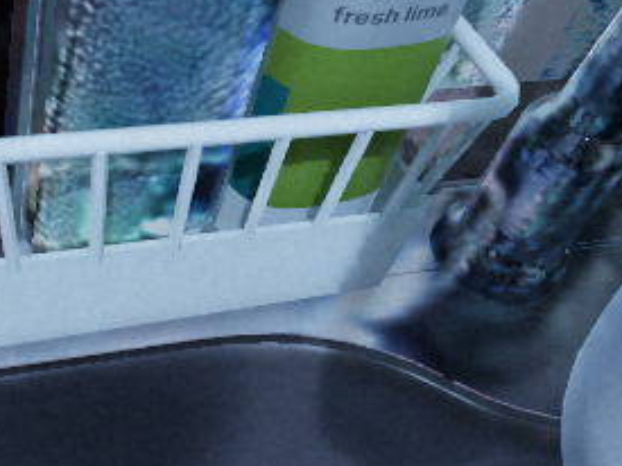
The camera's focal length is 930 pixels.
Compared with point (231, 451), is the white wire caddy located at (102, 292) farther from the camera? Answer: No.
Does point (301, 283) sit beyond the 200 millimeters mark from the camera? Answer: Yes.
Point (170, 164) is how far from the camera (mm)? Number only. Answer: 269
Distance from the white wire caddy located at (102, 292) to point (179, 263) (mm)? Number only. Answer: 25
